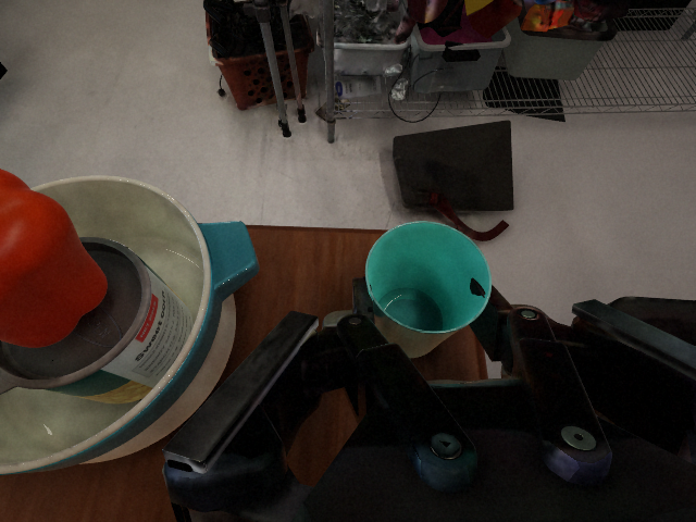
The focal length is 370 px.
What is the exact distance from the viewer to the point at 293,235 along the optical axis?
23.4 centimetres

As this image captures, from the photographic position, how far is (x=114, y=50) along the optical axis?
1521mm

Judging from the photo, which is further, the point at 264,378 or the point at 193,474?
the point at 264,378

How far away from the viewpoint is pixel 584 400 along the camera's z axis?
8.0 cm

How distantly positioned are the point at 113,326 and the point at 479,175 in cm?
102.6

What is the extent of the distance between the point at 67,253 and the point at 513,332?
0.460ft

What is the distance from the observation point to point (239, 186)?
1199 millimetres

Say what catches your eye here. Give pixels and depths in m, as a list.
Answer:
- dark grey bag (444, 179): 1.008 m
- teal cup (427, 266): 0.183 m

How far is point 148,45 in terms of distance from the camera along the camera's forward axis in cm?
153.8

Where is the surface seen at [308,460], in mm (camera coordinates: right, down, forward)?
(-19, 96, 177)

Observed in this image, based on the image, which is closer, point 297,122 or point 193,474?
point 193,474

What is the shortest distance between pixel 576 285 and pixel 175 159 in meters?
1.311

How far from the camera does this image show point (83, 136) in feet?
4.266

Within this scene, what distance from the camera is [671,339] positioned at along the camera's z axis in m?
0.100

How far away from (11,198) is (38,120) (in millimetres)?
1675

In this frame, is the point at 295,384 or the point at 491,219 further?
the point at 491,219

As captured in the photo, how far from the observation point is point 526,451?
7.5cm

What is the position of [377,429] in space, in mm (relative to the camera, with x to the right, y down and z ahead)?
(7, 38, 84)
